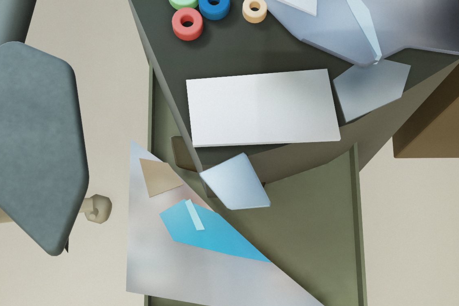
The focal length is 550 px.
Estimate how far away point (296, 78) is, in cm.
61.5
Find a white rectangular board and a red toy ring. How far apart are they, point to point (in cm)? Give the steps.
White rectangular board: pixel (306, 119), depth ≈ 60.5 cm
Red toy ring: pixel (194, 15), depth ≈ 61.8 cm
Gap in the image plane ≈ 17.4 cm
Depth gap = 61.8 - 60.5 = 1.3 cm
Straight-line distance = √(gap in the image plane² + depth gap²) = √(17.4² + 1.3²) = 17.4 cm
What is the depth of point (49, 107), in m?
0.552
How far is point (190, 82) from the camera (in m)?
0.609
